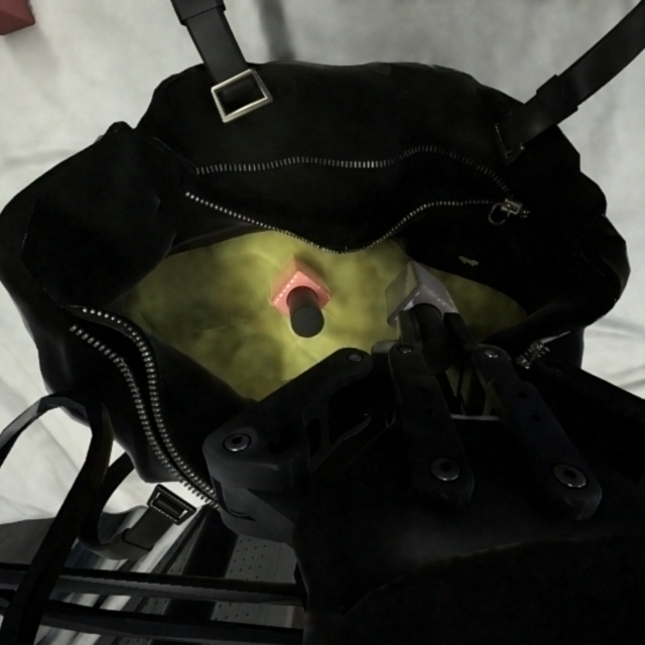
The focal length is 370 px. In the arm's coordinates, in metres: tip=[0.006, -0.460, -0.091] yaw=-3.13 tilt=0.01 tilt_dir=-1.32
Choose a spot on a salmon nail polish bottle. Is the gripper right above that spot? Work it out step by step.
Salmon nail polish bottle: at (284, 280)
Spot straight below the gripper: (424, 325)
Error right in the picture: about -0.078 m
Error up in the picture: about 0.004 m
Picture right, in the arm's axes = (cos(yaw), sin(yaw)) = (cos(-3.13), sin(-3.13)) = (-1.000, -0.012)
Picture up, in the arm's axes = (-sin(yaw), cos(yaw)) = (0.012, -1.000)
Move = error right * picture right + error up * picture up = -0.078 * (-1.000, -0.012) + 0.004 * (0.012, -1.000) = (0.078, -0.003) m
Target = tip + move = (0.006, -0.460) + (0.078, -0.003) = (0.084, -0.463) m
Distance to move = sqrt(0.078^2 + (-0.003)^2) = 0.078 m
Lined up (within 0.02 m)? 0.078 >= 0.02, so no
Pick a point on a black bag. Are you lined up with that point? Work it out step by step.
Black bag: at (408, 144)
Spot straight below the gripper: (424, 325)
Error right in the picture: about -0.009 m
Error up in the picture: about 0.080 m
Picture right, in the arm's axes = (cos(yaw), sin(yaw)) = (cos(-3.13), sin(-3.13)) = (-1.000, -0.012)
Picture up, in the arm's axes = (-sin(yaw), cos(yaw)) = (0.012, -1.000)
Move = error right * picture right + error up * picture up = -0.009 * (-1.000, -0.012) + 0.080 * (0.012, -1.000) = (0.010, -0.080) m
Target = tip + move = (0.006, -0.460) + (0.010, -0.080) = (0.016, -0.540) m
Distance to move = sqrt(0.010^2 + (-0.080)^2) = 0.081 m
Lined up (within 0.02 m)? 0.081 >= 0.02, so no
